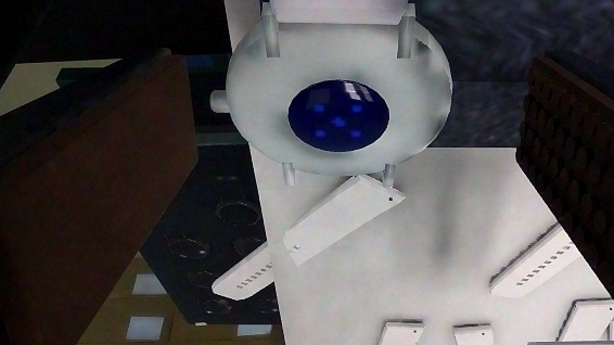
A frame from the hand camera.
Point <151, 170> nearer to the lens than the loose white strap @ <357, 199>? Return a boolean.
True
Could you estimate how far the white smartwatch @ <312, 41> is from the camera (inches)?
Approx. 3.5 inches
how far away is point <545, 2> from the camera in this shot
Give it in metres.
Approx. 0.115 metres
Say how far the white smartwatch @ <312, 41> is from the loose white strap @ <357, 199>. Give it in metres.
Approx. 0.107 metres
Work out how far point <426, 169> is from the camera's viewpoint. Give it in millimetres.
Approx. 182 millimetres
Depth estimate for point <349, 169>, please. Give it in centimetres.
Approx. 11.7 centimetres
